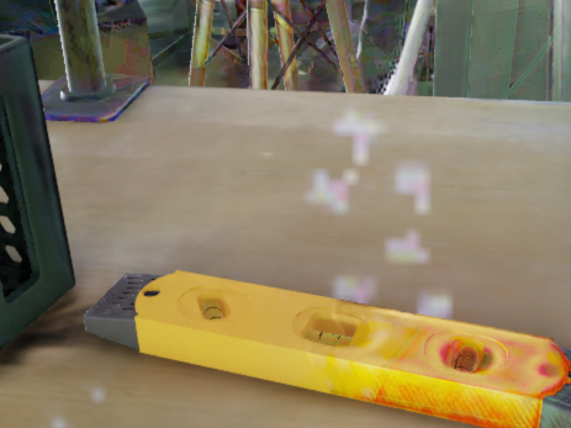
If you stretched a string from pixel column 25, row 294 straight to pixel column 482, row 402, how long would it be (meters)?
0.217 m
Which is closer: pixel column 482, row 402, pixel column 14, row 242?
Pixel column 482, row 402
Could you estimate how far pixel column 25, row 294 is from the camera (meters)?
0.412 m
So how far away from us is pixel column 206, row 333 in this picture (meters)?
0.379 m
